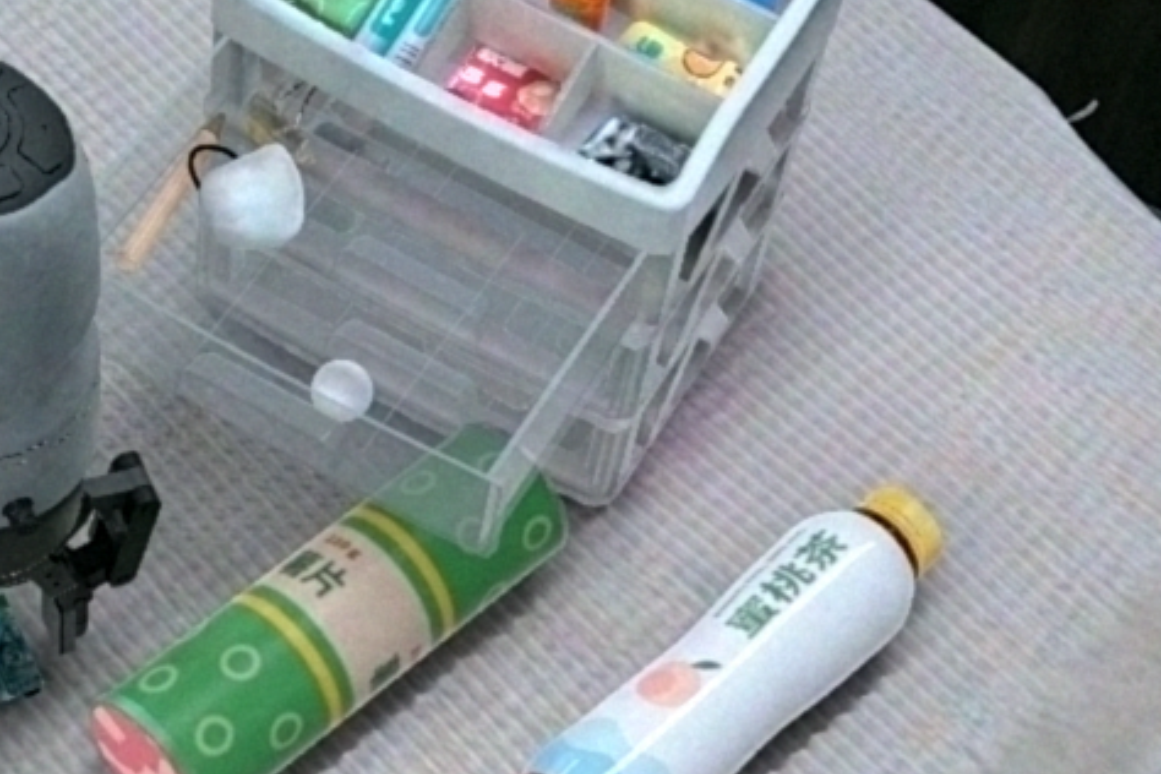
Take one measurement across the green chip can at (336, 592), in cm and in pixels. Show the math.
True span ≈ 6.5 cm
Edge pixels: (301, 547), (400, 673)
Span in pixels = sqrt((400 - 301)^2 + (673 - 547)^2) = 160 px
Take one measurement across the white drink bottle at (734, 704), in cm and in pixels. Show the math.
True span ≈ 5.4 cm
Edge pixels: (676, 642), (766, 739)
Span in pixels = sqrt((766 - 676)^2 + (739 - 642)^2) = 132 px
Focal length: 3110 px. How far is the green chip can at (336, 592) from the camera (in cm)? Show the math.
Distance from the camera = focal length * true span / span in pixels = 3110 * 6.5 / 160 = 126.3 cm
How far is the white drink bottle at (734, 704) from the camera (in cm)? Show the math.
Distance from the camera = focal length * true span / span in pixels = 3110 * 5.4 / 132 = 127.2 cm
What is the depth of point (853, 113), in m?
1.514
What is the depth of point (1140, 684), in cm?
134.7
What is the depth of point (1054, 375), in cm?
143.7
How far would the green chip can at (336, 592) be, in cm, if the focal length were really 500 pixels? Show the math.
Distance from the camera = focal length * true span / span in pixels = 500 * 6.5 / 160 = 20.3 cm
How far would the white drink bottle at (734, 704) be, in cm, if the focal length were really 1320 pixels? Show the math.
Distance from the camera = focal length * true span / span in pixels = 1320 * 5.4 / 132 = 54.0 cm
